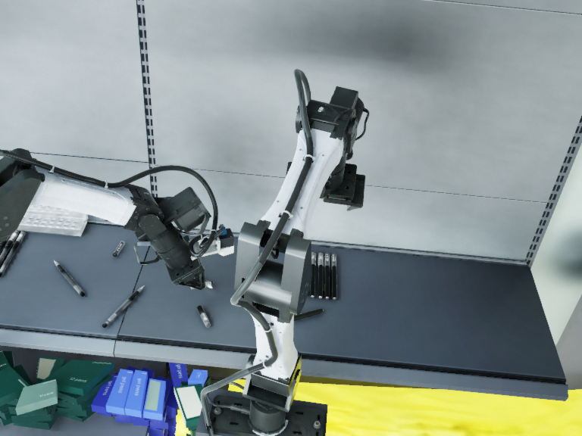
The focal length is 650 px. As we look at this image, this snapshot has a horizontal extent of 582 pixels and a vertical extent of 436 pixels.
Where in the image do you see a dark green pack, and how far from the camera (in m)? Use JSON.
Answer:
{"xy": [77, 384], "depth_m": 1.623}

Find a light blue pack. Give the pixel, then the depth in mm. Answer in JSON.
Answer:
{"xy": [135, 397], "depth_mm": 1624}

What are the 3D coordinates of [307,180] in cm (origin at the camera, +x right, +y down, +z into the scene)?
(2.2, -5.0, 87.4)

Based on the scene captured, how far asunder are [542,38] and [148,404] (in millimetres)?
1220

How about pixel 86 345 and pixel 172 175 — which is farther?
pixel 172 175

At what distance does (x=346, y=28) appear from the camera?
1.249 meters

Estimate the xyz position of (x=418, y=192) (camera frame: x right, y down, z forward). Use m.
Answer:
(0.289, -0.058, 1.476)

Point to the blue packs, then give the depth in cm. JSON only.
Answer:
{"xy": [121, 384], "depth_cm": 165.4}

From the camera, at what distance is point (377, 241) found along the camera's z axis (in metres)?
1.572

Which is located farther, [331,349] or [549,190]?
[549,190]

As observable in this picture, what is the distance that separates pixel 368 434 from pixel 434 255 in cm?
52.1

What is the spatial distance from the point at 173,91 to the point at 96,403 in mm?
816

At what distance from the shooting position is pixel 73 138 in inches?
56.53

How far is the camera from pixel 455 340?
1.362 metres

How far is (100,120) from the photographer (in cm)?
140.5

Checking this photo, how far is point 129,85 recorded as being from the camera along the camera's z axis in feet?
4.428

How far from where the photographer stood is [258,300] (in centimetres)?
87.5

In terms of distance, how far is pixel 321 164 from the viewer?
2.917 ft

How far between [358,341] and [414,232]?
338 millimetres
